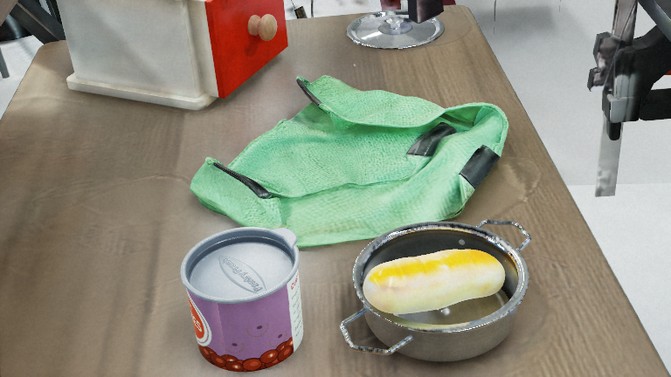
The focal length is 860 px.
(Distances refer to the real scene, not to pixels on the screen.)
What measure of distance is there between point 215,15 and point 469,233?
307 mm

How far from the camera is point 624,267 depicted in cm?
164.9

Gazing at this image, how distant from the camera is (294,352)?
1.609 ft

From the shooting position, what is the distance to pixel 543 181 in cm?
61.9

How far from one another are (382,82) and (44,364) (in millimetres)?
396

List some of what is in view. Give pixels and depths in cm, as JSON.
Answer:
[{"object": "bread roll", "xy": [446, 270], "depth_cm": 47.5}, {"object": "silver pot lid", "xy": [380, 25], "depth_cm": 87.2}, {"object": "green cloth", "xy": [437, 155], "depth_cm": 63.4}, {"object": "tin can", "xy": [235, 270], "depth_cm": 48.4}]

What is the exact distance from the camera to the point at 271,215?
0.592 metres

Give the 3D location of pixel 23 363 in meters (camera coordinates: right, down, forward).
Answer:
(-0.180, 0.101, 0.498)

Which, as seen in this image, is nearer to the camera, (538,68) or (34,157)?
(34,157)

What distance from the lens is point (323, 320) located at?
511mm

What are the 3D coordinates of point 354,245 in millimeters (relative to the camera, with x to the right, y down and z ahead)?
(12, 38, 571)

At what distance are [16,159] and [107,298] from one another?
21.6 centimetres

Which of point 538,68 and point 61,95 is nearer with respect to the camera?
point 61,95

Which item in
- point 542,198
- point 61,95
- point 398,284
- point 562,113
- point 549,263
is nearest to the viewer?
point 398,284

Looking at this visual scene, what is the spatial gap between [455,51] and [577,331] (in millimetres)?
388

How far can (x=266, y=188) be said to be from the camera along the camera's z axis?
0.624 m

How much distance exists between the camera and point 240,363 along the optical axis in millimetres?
475

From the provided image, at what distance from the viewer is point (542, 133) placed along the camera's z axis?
210.3 cm
